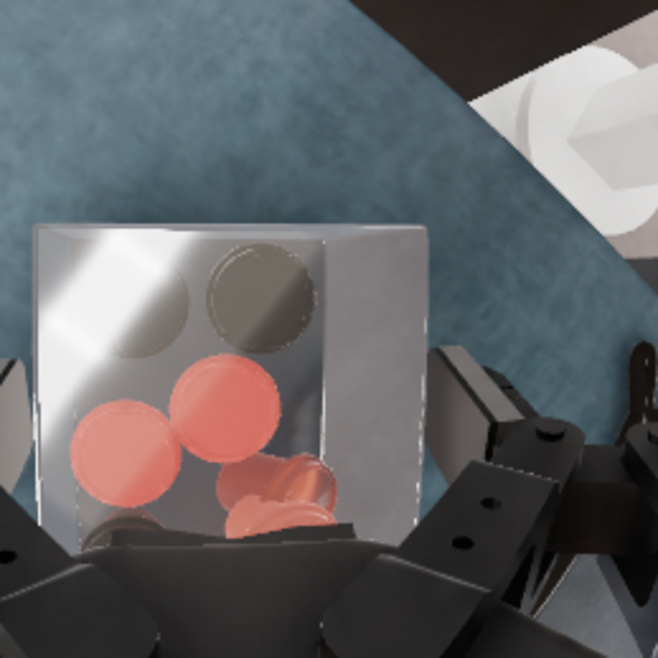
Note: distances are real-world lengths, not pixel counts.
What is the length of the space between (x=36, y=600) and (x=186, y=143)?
0.160 meters

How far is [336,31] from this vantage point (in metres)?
0.207

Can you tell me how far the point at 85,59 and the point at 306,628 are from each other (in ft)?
0.573

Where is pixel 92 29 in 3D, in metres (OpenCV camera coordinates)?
(-0.068, -0.089, 0.187)

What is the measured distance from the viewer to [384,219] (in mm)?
216

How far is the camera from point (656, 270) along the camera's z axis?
799 millimetres

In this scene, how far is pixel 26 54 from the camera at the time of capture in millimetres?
182

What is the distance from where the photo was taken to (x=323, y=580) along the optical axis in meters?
0.079

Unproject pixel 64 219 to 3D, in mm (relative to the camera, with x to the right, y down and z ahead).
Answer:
(-75, -31, 190)

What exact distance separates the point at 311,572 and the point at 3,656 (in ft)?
0.117

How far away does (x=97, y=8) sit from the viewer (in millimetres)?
186

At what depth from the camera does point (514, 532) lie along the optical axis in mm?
78

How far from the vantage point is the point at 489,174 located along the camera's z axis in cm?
22.4

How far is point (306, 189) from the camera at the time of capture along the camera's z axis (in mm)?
208

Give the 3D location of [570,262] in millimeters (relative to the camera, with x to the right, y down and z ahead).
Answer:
(84, -21, 236)
